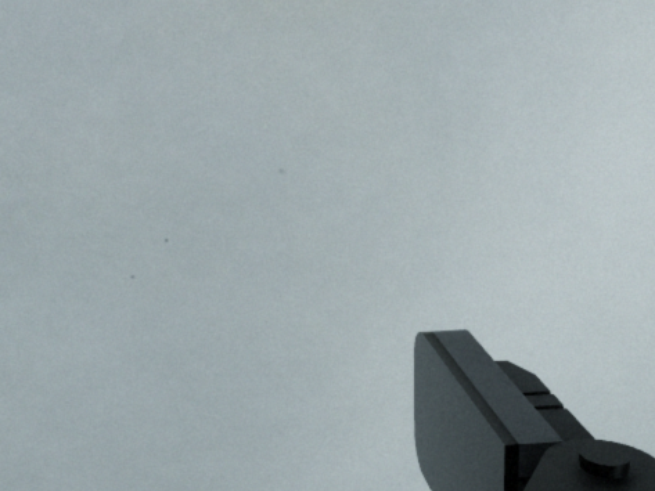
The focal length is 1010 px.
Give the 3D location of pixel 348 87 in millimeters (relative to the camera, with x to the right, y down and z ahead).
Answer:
(6, -44, 280)

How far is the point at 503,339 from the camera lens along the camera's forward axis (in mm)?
326

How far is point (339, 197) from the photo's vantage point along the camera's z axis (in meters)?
0.294

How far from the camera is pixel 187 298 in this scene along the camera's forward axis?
0.986 feet

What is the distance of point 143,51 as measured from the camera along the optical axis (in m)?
0.264

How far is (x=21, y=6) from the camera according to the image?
0.829 feet

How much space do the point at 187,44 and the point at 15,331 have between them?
0.102m

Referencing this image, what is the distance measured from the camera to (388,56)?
0.912 ft

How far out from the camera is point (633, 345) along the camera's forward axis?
33.5 centimetres

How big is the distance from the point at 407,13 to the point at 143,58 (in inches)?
2.85

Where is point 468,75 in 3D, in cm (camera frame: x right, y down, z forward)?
(3.9, -4.7, 28.5)

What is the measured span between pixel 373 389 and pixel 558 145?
0.307 ft

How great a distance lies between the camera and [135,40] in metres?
0.263

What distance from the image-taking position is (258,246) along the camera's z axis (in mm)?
297

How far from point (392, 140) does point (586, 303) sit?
84 mm

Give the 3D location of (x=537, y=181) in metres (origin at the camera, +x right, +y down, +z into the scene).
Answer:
(0.060, -0.019, 0.304)
